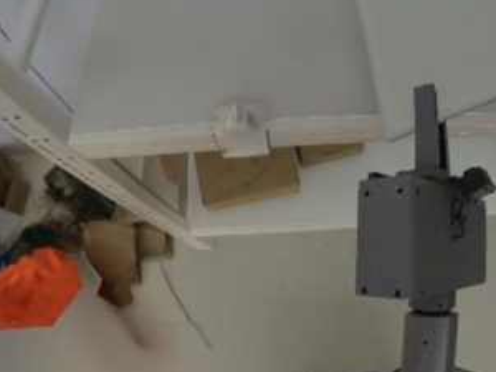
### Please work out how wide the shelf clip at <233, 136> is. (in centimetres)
5.3cm

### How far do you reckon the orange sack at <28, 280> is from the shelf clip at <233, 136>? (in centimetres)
100.5cm

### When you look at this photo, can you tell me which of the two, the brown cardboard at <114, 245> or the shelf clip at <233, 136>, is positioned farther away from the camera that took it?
The brown cardboard

